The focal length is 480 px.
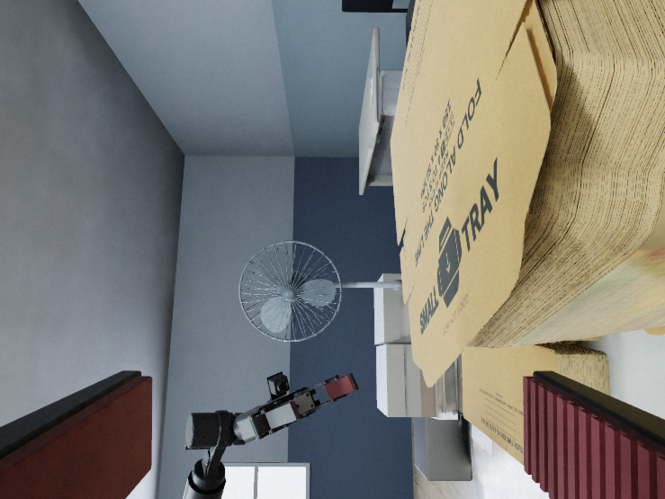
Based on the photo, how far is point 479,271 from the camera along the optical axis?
17.1 cm

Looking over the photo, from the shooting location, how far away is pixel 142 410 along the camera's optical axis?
10.4cm

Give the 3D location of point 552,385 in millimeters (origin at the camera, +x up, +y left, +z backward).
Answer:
(-29, -46, -102)

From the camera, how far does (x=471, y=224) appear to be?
0.180 meters

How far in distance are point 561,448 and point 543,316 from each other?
0.126 metres

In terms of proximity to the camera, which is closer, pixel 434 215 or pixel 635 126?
pixel 635 126

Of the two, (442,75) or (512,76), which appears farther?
(442,75)

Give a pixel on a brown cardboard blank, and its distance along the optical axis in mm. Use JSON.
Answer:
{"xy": [489, 142], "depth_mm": 161}

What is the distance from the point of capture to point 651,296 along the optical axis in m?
0.194

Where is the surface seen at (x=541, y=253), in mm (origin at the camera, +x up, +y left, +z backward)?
(-1, -70, -162)

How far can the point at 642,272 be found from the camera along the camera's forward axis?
169 mm

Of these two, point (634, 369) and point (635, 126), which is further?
point (634, 369)

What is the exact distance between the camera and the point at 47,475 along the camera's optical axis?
69 mm

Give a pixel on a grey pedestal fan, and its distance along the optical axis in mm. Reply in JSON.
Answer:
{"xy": [293, 290], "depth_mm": 2068}

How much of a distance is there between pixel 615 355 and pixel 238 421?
0.571 meters

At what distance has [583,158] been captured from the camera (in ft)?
0.462

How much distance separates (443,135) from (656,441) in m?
0.175

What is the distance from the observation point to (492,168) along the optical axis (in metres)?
0.158
